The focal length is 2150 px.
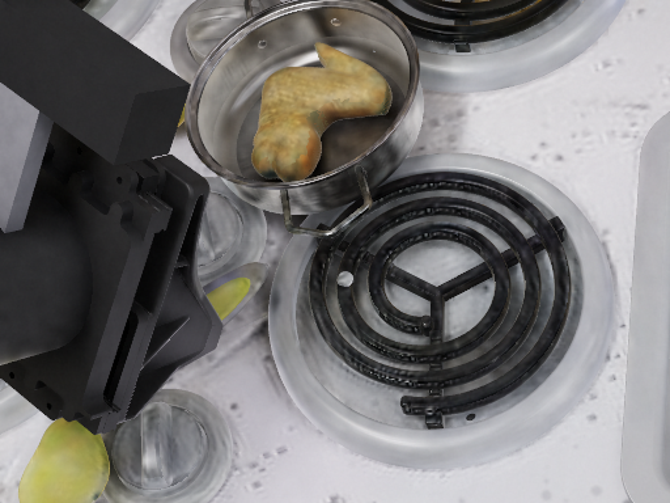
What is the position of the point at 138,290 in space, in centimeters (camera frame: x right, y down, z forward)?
(-6.8, 1.3, 74.0)

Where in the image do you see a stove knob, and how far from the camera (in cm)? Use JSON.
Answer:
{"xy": [165, 449], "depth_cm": 80.7}

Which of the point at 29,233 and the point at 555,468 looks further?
the point at 555,468

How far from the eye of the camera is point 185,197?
719 mm

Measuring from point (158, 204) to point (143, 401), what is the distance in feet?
0.313

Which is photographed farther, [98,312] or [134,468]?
[134,468]

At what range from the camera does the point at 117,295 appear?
0.714 metres

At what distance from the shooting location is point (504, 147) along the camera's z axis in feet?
2.840

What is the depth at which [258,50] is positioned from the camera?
89.0 centimetres

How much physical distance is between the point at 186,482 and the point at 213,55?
0.593 feet

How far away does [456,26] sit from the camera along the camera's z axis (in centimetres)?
87.5

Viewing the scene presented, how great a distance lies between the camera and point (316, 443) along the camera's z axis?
0.817 metres

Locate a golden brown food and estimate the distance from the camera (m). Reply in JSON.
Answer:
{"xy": [296, 122], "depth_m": 0.855}

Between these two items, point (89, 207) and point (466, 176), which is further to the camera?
point (466, 176)

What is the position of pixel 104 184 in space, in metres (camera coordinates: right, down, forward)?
(-0.077, -0.022, 0.716)

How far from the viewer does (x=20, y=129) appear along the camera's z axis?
0.683 metres

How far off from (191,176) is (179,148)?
0.172 m

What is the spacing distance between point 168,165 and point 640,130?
22.4cm

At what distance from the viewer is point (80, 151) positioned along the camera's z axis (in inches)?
28.44
